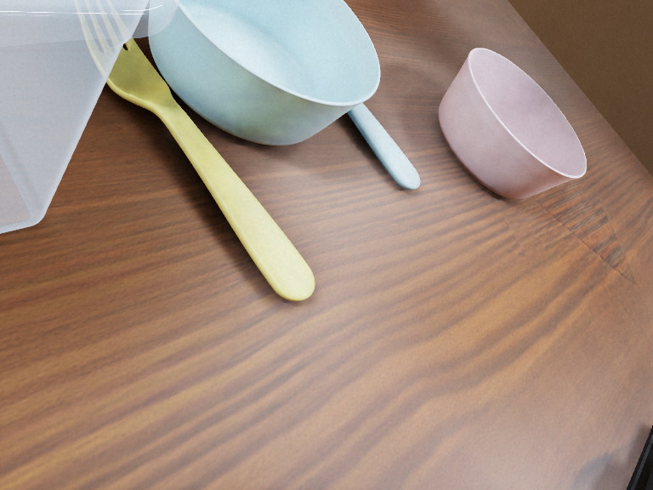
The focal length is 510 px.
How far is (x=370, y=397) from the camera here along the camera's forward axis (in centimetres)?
21.3

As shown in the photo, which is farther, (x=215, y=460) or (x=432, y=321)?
(x=432, y=321)

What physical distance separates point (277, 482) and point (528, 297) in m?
0.22

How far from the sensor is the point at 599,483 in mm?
268

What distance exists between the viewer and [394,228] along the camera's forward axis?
0.28 metres

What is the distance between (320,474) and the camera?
0.18 metres

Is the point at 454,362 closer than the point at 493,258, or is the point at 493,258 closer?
the point at 454,362

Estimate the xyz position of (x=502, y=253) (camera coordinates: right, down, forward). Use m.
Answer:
(0.115, 0.006, 0.336)

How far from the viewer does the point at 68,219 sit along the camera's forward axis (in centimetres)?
17.9

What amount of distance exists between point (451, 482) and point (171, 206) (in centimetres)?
16.2

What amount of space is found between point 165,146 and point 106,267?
67 millimetres

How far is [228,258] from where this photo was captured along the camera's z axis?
8.24 inches

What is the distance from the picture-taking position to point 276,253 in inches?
8.37

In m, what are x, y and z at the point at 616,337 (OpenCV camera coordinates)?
(0.206, 0.065, 0.366)

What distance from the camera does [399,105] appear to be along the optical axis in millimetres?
363

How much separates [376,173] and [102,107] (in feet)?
0.50
